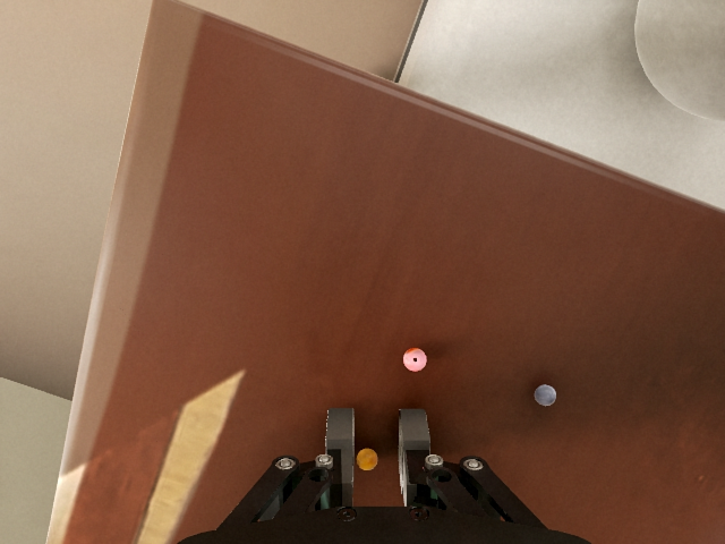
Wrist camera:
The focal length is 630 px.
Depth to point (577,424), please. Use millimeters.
193 mm
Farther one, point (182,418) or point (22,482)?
Point (22,482)
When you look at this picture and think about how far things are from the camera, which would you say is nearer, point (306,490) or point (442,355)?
Point (306,490)
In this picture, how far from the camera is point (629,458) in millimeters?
197 mm
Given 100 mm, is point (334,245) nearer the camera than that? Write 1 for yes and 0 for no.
0
